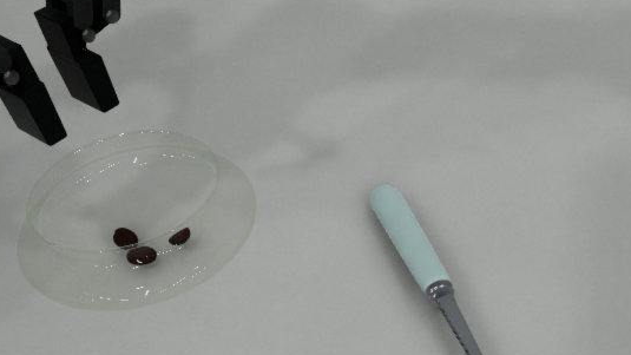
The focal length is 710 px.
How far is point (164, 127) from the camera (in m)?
0.337
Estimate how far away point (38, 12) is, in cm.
22.4
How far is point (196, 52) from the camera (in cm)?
38.3
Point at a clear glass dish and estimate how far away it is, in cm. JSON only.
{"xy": [93, 195], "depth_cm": 30.1}
